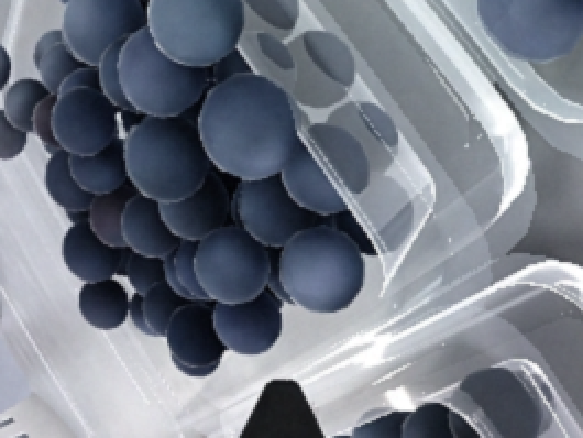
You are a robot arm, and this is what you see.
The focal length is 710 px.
Prompt: What's the range from the camera to the spot at (x=135, y=256)?
Response: Roughly 6.1 inches.

Prompt: Checking: how far is the open clamshell at (x=399, y=368) from my camera right now?
Response: Roughly 4.4 inches.

Prompt: Looking at this photo, is the spot at (x=172, y=194) or the blueberries at (x=179, y=25) farther from where the picture was taken?
Response: The spot at (x=172, y=194).

Prompt: If you measured straight from the open clamshell at (x=399, y=368) to the blueberries at (x=179, y=25) with a ruler, what would you get?
Response: Roughly 2.5 inches.

Prompt: camera to the spot at (x=89, y=313) distance pls
Response: Roughly 6.3 inches.

Prompt: I'd like the distance from the camera to the spot at (x=69, y=243).
Response: Roughly 6.0 inches.

